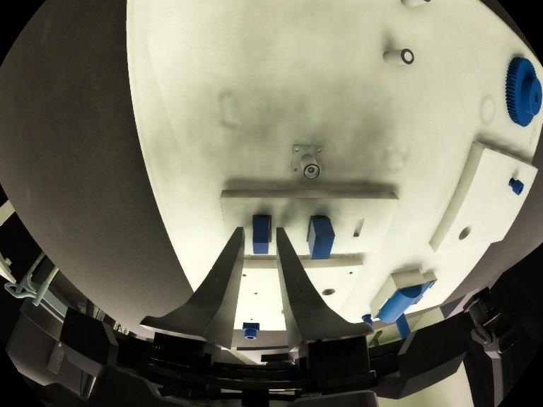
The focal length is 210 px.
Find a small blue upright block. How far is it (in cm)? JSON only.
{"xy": [261, 235], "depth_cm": 12.0}
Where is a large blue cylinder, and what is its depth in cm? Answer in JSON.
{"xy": [389, 307], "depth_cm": 17.9}
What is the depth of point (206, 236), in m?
0.150
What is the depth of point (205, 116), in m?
0.102
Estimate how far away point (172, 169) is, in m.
0.119
